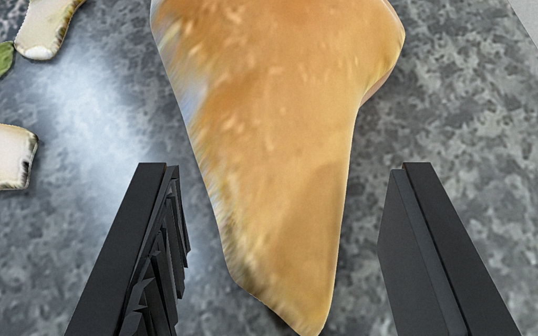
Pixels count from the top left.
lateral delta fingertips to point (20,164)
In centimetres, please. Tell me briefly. Best guess: 10 centimeters to the left.
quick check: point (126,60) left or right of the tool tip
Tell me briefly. Should be left.
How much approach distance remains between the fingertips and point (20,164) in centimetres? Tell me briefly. Roughly 7 centimeters.
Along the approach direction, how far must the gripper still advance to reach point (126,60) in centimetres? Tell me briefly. 12 centimeters or so.
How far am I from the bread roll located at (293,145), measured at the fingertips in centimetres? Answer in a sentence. Distance is 3 centimeters.
